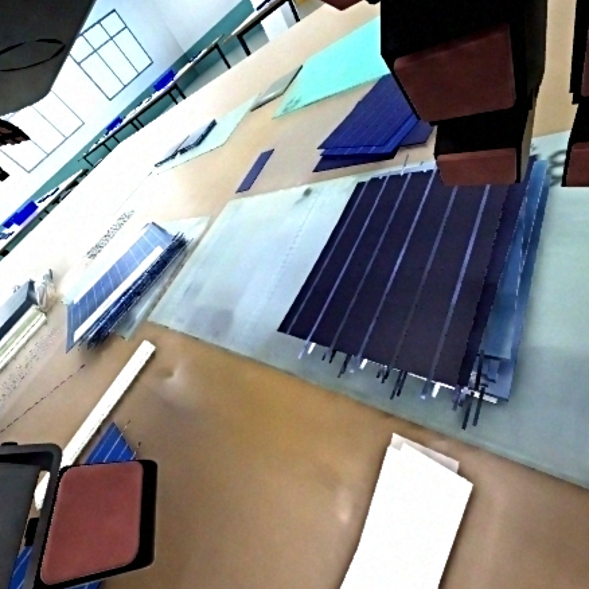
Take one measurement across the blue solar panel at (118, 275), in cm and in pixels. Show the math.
Actual size: about 21.0 cm
Edge pixels: (67, 329), (161, 232)
Apparent size = sqrt((161 - 67)^2 + (329 - 232)^2) = 135 px
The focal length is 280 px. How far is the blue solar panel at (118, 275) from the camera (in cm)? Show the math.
Distance = focal length * actual size / apparent size = 280 * 21.0 / 135 = 43.6 cm
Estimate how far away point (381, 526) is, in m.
0.134
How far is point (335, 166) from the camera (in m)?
0.354
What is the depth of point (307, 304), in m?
0.200
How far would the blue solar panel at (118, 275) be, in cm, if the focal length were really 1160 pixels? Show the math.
Distance = focal length * actual size / apparent size = 1160 * 21.0 / 135 = 180.4 cm
